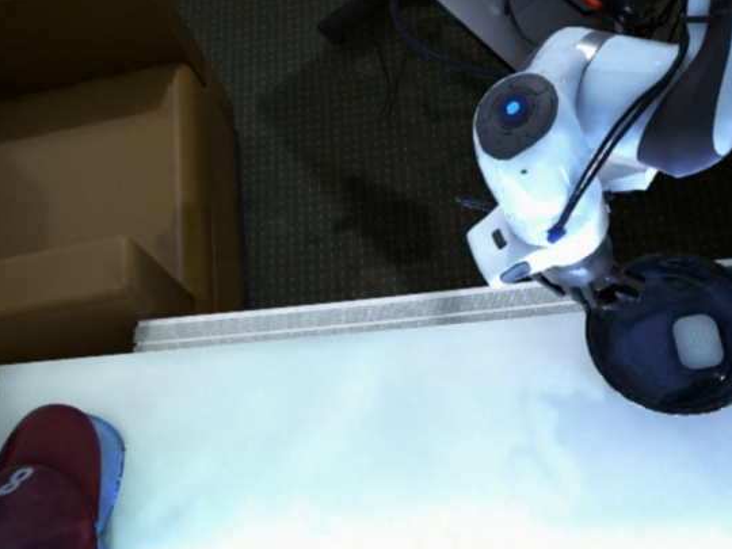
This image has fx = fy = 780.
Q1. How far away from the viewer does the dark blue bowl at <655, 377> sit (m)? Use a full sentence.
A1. Looking through the camera, the dark blue bowl at <655, 377> is about 0.87 m away.

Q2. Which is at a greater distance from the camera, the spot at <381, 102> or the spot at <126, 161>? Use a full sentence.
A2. Of the spot at <381, 102> and the spot at <126, 161>, the one with the larger depth is the spot at <381, 102>.

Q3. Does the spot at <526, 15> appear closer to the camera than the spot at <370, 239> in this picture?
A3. yes

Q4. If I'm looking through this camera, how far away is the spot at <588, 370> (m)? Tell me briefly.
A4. The depth of the spot at <588, 370> is 0.94 m.

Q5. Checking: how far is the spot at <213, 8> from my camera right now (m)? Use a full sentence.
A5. The camera is separated from the spot at <213, 8> by 2.30 m.

